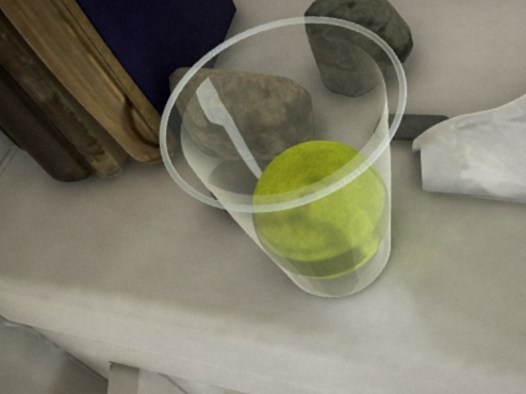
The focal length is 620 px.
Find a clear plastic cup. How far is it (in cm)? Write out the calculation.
Pixel: (261, 117)
Opposite edges: (268, 255), (292, 18)
Apparent span = sqrt((292 - 268)^2 + (255 - 18)^2) = 238 px
True span ≈ 10.0 cm
Depth = focal length * true span / apparent span = 620 * 10.0 / 238 = 26.1 cm
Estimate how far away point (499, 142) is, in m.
0.30
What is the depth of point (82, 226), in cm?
38.1
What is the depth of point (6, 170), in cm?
42.8
